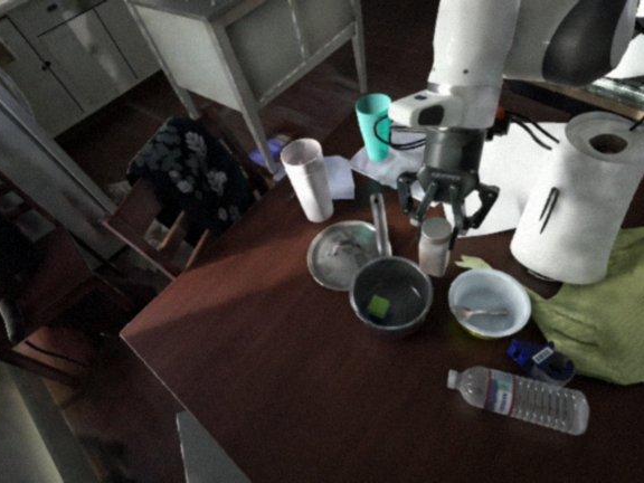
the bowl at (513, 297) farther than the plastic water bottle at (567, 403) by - 0.142 metres
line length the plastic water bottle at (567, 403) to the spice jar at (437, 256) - 0.286 metres
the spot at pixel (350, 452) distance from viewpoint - 0.617 metres
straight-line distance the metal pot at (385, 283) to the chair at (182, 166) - 0.565 metres
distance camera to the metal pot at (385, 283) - 0.784 metres
